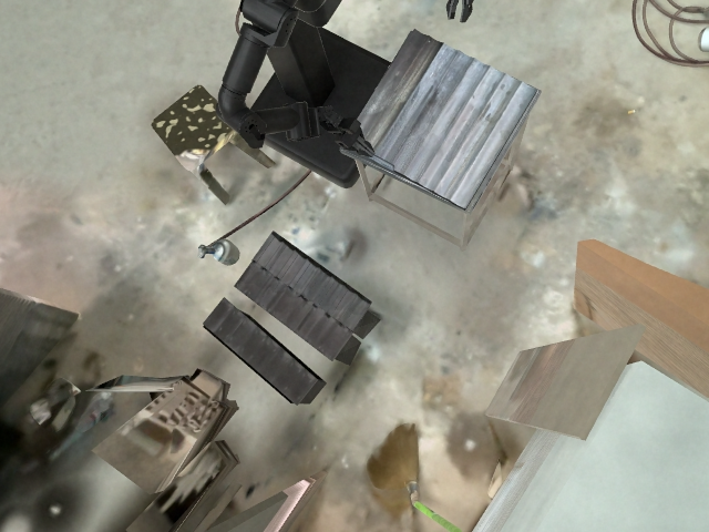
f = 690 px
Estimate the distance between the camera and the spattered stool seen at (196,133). 2.79 m
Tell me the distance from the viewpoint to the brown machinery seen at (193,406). 2.65 m
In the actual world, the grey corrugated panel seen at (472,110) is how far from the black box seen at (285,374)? 1.17 m
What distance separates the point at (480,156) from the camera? 2.31 m
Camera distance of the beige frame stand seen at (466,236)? 2.75 m
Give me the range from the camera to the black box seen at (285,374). 2.56 m
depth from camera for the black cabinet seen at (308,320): 2.59 m
